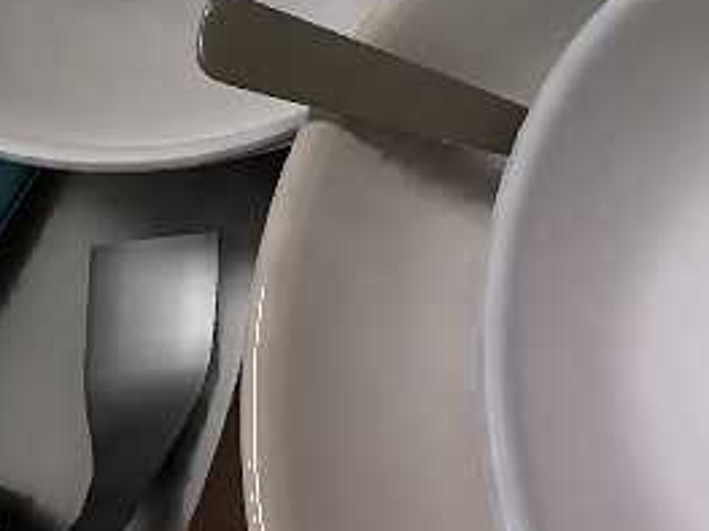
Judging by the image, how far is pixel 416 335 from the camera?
93 mm

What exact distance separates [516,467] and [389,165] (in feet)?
0.148

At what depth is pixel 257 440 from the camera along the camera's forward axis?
0.226 feet

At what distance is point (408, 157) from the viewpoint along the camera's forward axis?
8.9 centimetres

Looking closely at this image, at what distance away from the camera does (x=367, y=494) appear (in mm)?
79

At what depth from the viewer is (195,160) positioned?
92 millimetres

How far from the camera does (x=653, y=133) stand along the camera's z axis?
0.078 metres

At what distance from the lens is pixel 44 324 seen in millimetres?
146

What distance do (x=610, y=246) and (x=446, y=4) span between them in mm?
39

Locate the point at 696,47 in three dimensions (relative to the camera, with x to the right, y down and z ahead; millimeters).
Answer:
(43, -28, 72)

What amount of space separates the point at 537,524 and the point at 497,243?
0.023 metres

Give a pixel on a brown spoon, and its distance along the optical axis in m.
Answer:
(419, 92), 0.079 m

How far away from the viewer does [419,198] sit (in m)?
0.093

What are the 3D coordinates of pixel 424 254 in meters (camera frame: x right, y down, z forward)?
(0.011, -0.002, 0.095)
